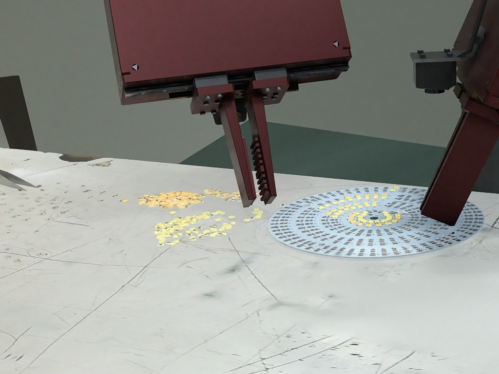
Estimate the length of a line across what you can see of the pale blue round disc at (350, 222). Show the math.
Real size ≈ 13.9 cm
Edge pixels: (267, 225), (484, 219)
Size in the image = √((484 - 267)² + (225 - 219)²) = 217 px
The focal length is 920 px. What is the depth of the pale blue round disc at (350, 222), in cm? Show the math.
Depth = focal length × real size / size in the image = 920 × 13.9 / 217 = 58.9 cm
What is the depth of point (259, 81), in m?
0.631
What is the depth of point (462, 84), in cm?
58.5
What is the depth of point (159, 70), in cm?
61.8
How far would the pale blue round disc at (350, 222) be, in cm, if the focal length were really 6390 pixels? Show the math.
Depth = focal length × real size / size in the image = 6390 × 13.9 / 217 = 409.3 cm
